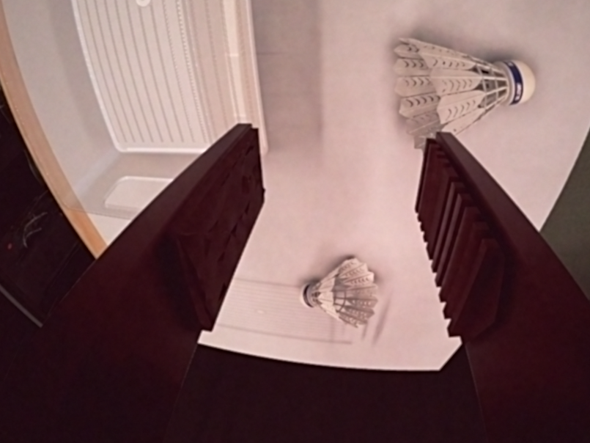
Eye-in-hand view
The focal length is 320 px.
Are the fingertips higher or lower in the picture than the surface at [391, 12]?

Lower.

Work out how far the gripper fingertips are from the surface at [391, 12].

12.1 cm.

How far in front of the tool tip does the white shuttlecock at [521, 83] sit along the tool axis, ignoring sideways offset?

8.6 cm.

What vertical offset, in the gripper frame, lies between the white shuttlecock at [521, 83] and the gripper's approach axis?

1.3 cm up.

